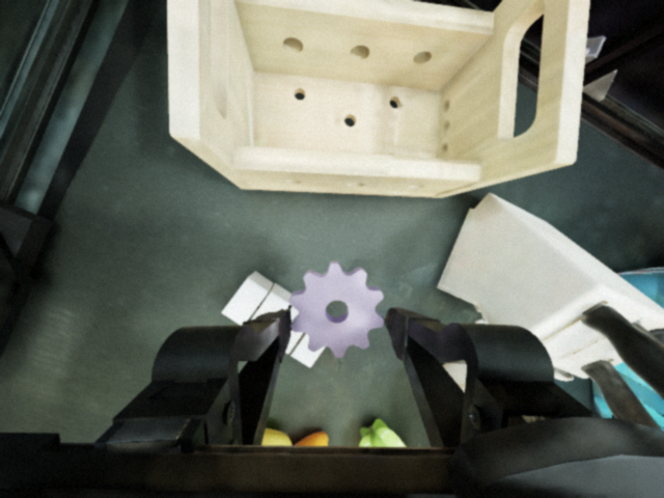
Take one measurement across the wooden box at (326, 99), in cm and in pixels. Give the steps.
Real size ≈ 20.2 cm
Endpoints: (169, 99), (582, 99)
Size in pixels = 582 − 169 = 413 px
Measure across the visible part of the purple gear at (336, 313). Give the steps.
Real size ≈ 5.5 cm
Endpoints: (336, 261), (336, 357)
Size in pixels = 357 − 261 = 96 px
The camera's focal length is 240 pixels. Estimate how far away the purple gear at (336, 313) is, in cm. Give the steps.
Distance = focal length × real size / size in pixels = 240 × 5.5 / 96 = 13.8 cm
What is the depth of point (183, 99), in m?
0.10
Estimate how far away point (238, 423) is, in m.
0.07
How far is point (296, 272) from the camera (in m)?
0.24
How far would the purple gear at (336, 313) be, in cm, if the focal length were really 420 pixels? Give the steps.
Distance = focal length × real size / size in pixels = 420 × 5.5 / 96 = 24.1 cm
